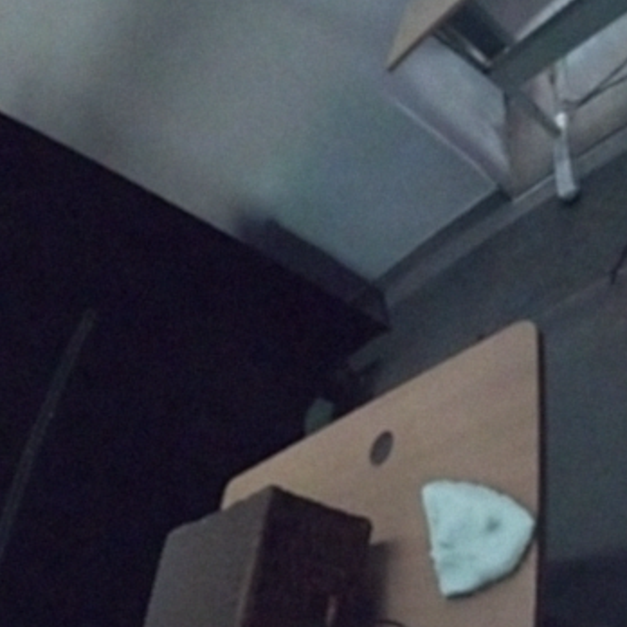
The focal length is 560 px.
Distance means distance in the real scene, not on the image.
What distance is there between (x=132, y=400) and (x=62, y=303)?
0.511 meters

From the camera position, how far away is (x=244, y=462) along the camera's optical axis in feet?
6.896

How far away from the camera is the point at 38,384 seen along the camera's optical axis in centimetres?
182.1

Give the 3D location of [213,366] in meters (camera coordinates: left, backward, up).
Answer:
(0.420, -2.322, -0.213)

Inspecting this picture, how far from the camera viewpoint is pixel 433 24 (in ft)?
4.313

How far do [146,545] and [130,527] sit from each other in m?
0.083

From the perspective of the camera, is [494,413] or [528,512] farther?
[494,413]

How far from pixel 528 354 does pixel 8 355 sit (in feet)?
5.929

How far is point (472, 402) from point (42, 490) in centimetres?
158.9

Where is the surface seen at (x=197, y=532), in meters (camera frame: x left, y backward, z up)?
(0.157, -0.674, -0.273)

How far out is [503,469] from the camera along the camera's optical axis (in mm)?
489

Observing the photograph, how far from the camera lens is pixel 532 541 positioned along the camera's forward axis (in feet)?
1.358

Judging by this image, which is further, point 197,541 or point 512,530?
point 197,541

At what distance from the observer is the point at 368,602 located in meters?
0.557

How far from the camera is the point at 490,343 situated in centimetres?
60.6

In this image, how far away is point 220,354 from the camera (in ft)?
7.615

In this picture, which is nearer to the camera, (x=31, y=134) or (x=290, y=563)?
(x=290, y=563)
